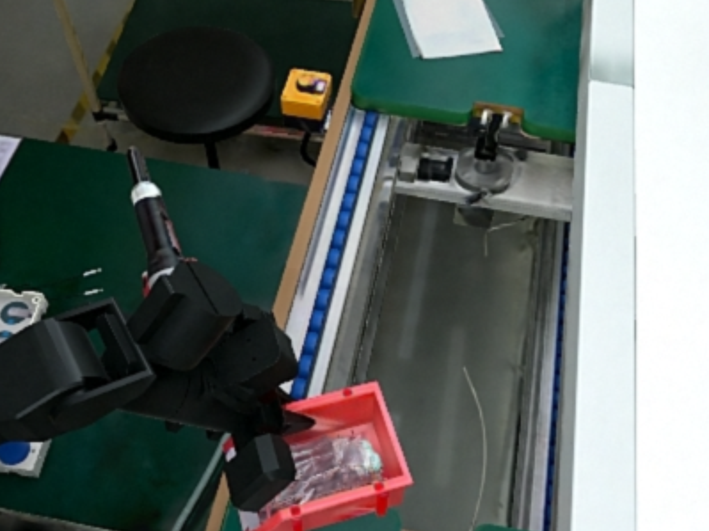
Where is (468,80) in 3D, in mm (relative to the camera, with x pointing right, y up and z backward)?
(193, 311, -1334)

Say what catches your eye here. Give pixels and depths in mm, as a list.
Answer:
- pallet stopper [514,185]: 1369 mm
- red bin [318,512]: 653 mm
- green conveyor pallet [528,15]: 1445 mm

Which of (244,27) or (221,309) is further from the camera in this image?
(244,27)

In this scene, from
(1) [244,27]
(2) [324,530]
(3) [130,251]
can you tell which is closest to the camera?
(2) [324,530]

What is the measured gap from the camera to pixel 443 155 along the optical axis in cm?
140.9

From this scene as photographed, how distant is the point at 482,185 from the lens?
1.342 meters

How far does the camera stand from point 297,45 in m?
2.372

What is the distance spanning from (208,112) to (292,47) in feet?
2.700

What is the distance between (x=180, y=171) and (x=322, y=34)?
1291 mm

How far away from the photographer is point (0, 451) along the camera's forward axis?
34.92 inches

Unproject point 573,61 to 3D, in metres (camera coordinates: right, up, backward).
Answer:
(0.381, 0.353, -1.372)

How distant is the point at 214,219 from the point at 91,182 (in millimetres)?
214

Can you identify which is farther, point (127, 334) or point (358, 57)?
point (358, 57)

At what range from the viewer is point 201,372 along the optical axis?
1.970 ft

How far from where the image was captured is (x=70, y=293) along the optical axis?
3.619ft

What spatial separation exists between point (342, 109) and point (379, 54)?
142mm

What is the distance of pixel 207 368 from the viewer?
60.8cm

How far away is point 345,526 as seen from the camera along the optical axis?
863 millimetres
